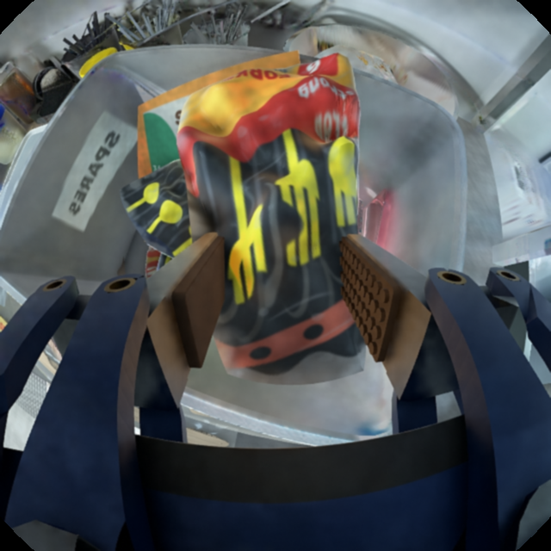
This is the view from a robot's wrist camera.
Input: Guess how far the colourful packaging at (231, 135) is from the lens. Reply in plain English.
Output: 8.6 centimeters or so.
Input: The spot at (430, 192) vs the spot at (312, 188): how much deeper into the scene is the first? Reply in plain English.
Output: by 6.1 centimeters
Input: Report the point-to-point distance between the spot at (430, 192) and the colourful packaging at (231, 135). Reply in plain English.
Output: Just about 13.0 centimeters.
